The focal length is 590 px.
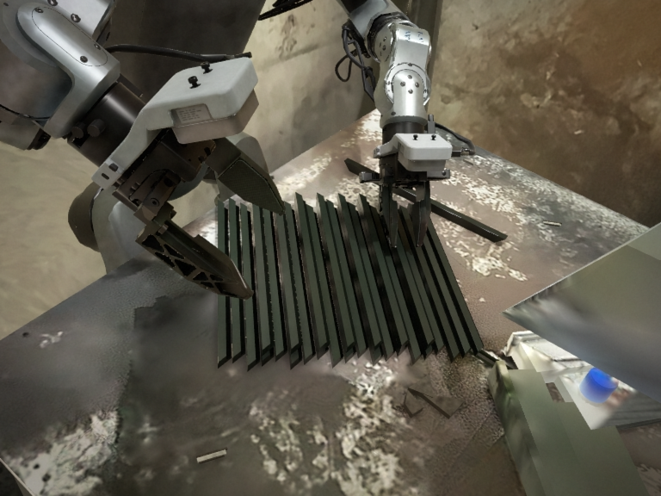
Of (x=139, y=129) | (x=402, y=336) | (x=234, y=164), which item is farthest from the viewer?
(x=402, y=336)

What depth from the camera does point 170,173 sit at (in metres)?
0.35

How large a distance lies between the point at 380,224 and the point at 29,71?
0.47 m

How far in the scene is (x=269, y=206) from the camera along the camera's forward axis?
17.07 inches

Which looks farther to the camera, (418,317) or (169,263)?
(418,317)

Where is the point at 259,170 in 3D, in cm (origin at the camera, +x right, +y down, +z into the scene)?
(-5.1, -5.6, 41.9)

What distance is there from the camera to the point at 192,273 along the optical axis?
0.35m

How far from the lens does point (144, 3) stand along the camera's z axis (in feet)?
1.95

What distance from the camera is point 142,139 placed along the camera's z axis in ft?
1.09

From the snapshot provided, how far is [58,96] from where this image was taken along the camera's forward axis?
0.34 metres

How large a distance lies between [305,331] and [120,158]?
0.30 metres

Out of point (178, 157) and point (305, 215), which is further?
point (305, 215)

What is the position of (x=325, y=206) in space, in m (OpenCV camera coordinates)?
(-0.006, -0.051, 0.717)

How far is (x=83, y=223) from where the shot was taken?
0.79m

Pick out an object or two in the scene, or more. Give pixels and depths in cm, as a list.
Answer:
- dark moulding strip (423,328): 59.3 cm

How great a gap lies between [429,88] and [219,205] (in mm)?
283

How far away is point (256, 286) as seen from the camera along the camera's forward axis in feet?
2.04

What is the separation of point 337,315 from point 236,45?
367mm
